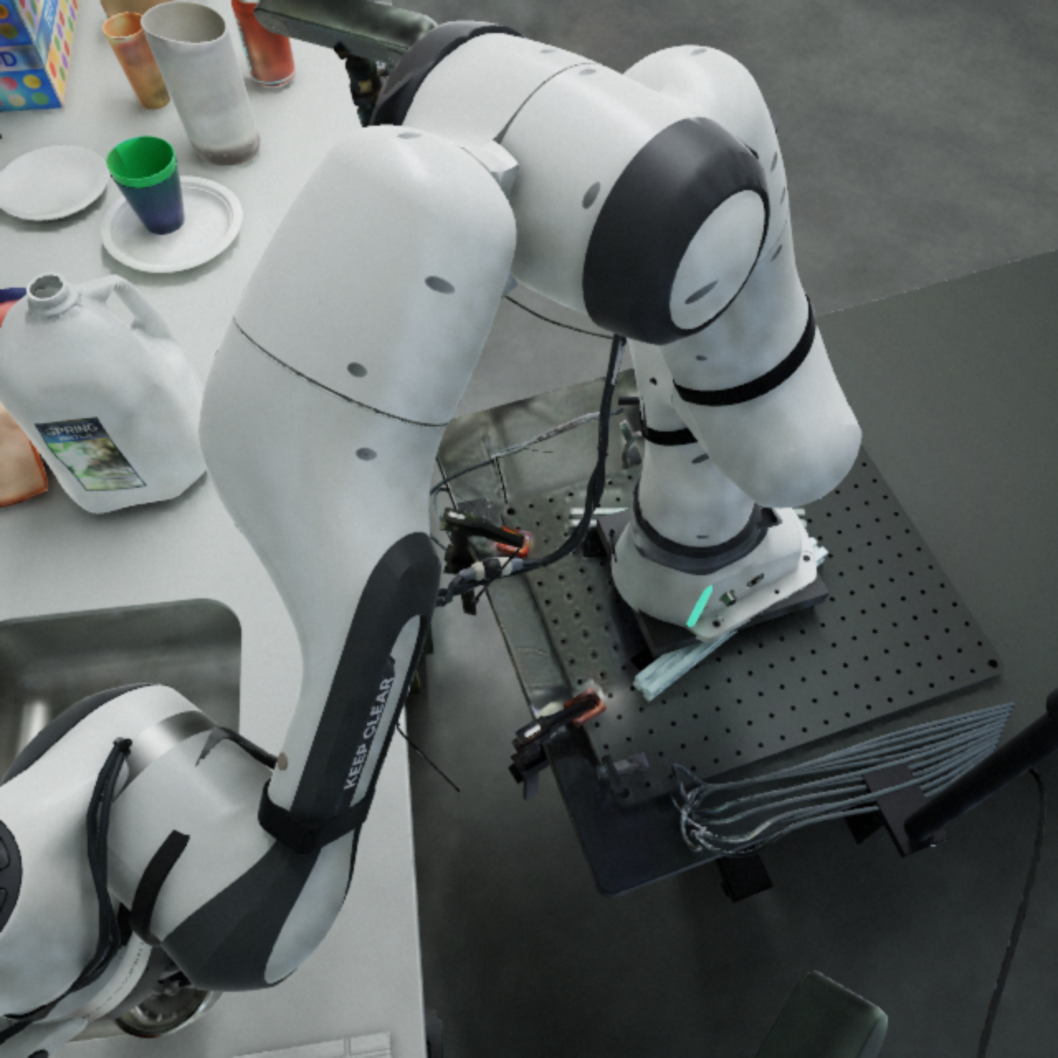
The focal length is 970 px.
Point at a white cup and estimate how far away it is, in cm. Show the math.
Position in the image: (182, 52)
Edge pixels: (170, 96), (239, 67)
Size in pixels = sqrt((239 - 170)**2 + (96 - 67)**2) = 75 px
True size ~ 9.5 cm
Distance = focal length * true size / size in pixels = 970 * 9.5 / 75 = 122.9 cm
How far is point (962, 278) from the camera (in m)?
1.365
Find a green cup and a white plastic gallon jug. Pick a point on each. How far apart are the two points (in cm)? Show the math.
Green cup: at (129, 171), depth ~ 118.1 cm
White plastic gallon jug: at (119, 453), depth ~ 91.6 cm
Gap in the image plane ~ 38.0 cm
Depth gap = 118.1 - 91.6 = 26.5 cm
Straight-line distance = sqrt(gap in the image plane**2 + depth gap**2) = sqrt(38.0**2 + 26.5**2) = 46.3 cm
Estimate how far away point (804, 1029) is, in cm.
44.1
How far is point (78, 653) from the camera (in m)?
1.040
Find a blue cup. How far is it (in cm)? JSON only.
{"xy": [164, 202], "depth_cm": 116.6}
